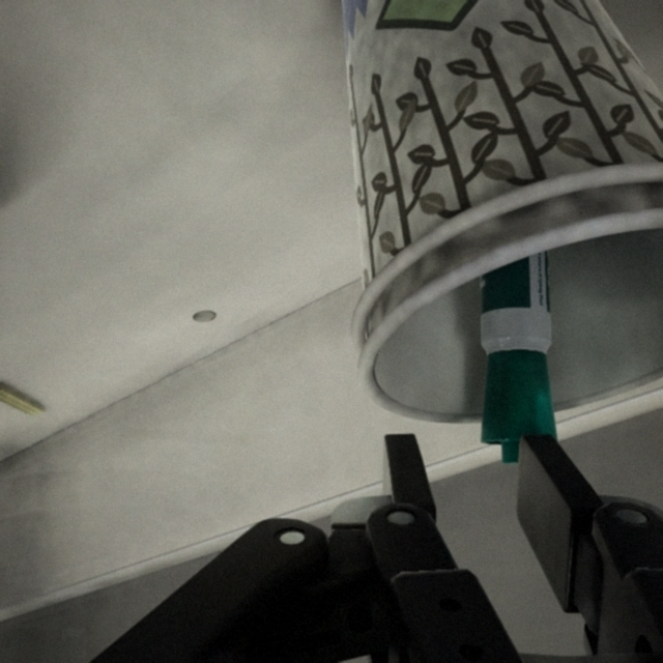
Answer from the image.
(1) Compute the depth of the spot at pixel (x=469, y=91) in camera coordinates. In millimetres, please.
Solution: about 143 millimetres
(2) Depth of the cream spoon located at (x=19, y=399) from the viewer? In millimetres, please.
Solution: about 414 millimetres
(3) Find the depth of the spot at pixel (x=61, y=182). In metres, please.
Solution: about 0.266 metres
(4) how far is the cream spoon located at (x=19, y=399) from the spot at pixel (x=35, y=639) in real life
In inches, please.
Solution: about 6.3 inches
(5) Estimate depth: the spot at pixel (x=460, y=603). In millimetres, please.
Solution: about 92 millimetres
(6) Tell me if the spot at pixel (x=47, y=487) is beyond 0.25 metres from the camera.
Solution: yep
